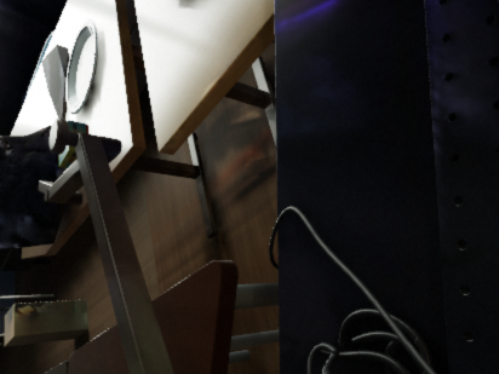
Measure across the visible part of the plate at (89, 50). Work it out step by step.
True span ≈ 26.0 cm
Opposite edges: (72, 114), (91, 19)
Apparent span = √((91 - 72)² + (114 - 19)²) = 97 px
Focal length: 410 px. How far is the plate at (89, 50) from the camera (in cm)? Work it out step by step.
Depth = focal length × true span / apparent span = 410 × 26.0 / 97 = 109.9 cm
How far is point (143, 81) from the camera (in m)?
2.351
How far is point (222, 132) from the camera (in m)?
1.932
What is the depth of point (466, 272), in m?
0.235
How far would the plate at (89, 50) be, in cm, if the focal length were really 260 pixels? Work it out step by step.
Depth = focal length × true span / apparent span = 260 × 26.0 / 97 = 69.7 cm
